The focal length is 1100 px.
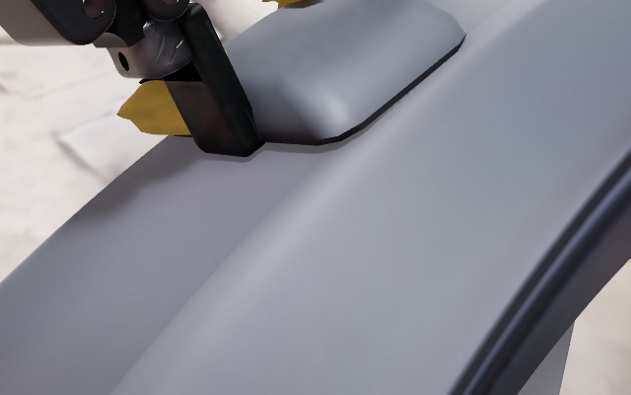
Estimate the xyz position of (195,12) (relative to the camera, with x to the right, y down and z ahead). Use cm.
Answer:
(-2.7, -4.1, 24.6)

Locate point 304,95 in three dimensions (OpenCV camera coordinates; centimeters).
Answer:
(-0.3, -2.3, 24.5)

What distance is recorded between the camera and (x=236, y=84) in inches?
10.02

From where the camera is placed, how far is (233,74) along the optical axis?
0.832 ft

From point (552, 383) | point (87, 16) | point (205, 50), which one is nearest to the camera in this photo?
point (87, 16)

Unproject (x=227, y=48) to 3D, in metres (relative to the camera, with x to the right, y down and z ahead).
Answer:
(-0.023, -0.038, 0.285)

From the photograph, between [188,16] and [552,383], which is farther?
[552,383]

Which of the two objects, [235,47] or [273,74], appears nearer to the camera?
[273,74]

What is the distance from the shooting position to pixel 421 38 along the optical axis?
257mm

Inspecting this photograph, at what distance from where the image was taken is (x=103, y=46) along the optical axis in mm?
248

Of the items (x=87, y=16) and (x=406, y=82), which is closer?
(x=87, y=16)

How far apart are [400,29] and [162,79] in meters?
0.061

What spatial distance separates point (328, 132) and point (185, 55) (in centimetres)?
3.7

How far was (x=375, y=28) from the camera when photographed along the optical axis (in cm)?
25.8

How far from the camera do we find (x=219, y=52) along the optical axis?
0.251 m

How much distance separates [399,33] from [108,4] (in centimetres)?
6.8

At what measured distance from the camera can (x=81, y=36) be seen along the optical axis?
226mm

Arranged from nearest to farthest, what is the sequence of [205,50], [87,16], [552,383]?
[87,16] → [205,50] → [552,383]

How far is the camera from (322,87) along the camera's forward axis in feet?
0.804

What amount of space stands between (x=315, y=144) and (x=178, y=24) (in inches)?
1.60

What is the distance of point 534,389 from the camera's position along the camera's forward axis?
0.894 ft

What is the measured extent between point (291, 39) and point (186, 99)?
29 mm
